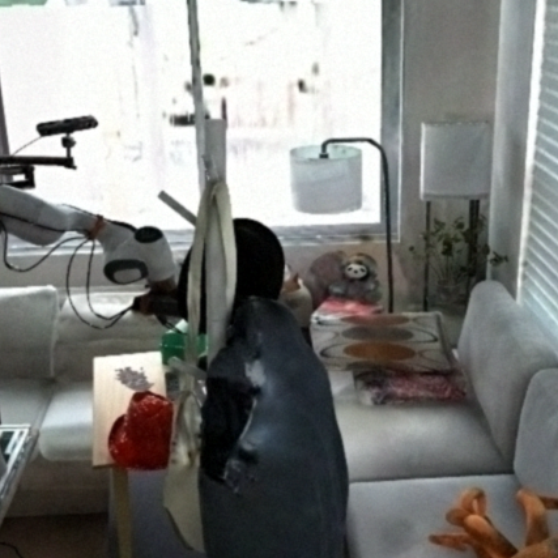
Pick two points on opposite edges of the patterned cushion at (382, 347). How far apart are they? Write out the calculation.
Real size ≈ 21.5 cm
Endpoints: (381, 313), (383, 370)
Size in pixels = √((383 - 381)² + (370 - 313)²) = 57 px
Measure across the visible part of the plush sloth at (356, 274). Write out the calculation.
Real size ≈ 20.4 cm
Endpoints: (356, 253), (356, 300)
Size in pixels = 300 - 253 = 47 px
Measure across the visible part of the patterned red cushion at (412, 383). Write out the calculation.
Real size ≈ 41.3 cm
Endpoints: (356, 393), (463, 375)
Size in pixels = √((463 - 356)² + (393 - 375)²) = 109 px
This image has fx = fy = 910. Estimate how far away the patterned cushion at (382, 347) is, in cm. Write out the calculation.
Distance = focal length · real size / size in pixels = 910 · 21.5 / 57 = 343.2 cm
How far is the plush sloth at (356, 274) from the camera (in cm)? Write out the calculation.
Distance = focal length · real size / size in pixels = 910 · 20.4 / 47 = 395.0 cm
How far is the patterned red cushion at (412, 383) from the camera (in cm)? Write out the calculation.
Distance = focal length · real size / size in pixels = 910 · 41.3 / 109 = 344.8 cm
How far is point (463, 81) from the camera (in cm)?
393.1
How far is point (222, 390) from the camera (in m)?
1.646
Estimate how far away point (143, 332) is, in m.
3.662
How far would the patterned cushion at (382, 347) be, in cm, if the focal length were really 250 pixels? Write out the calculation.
Distance = focal length · real size / size in pixels = 250 · 21.5 / 57 = 94.3 cm
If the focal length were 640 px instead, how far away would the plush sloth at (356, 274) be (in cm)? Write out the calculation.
Distance = focal length · real size / size in pixels = 640 · 20.4 / 47 = 277.8 cm
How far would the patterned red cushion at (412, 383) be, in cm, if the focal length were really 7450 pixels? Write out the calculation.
Distance = focal length · real size / size in pixels = 7450 · 41.3 / 109 = 2822.8 cm
